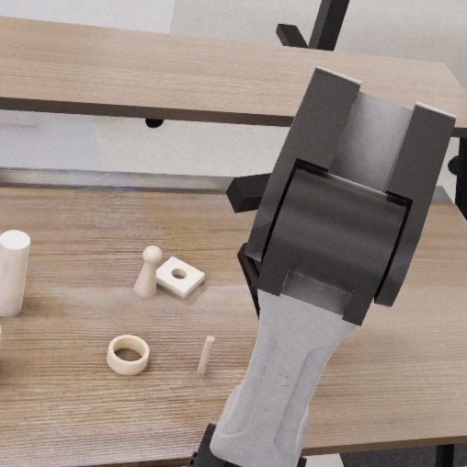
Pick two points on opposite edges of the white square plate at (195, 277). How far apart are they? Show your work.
Actual span ≈ 4.6 cm
Endpoints: (159, 267), (195, 286)
Span in the image = √((195 - 159)² + (286 - 267)²) = 41 px
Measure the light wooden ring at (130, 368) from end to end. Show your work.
Actual span ≈ 4.0 cm
Endpoints: (107, 350), (147, 358)
Span in the image = √((147 - 107)² + (358 - 350)²) = 41 px
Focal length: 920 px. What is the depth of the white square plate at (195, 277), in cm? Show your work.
Distance = focal length × actual span / span in the image = 920 × 4.6 / 41 = 103.2 cm
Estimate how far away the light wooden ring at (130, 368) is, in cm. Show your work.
Distance = focal length × actual span / span in the image = 920 × 4.0 / 41 = 89.8 cm
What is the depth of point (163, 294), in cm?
101.5
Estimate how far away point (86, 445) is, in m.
0.835
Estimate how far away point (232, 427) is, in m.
0.655
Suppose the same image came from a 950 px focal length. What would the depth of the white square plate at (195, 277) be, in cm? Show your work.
Distance = focal length × actual span / span in the image = 950 × 4.6 / 41 = 106.6 cm
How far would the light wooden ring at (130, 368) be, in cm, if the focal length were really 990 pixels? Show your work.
Distance = focal length × actual span / span in the image = 990 × 4.0 / 41 = 96.6 cm
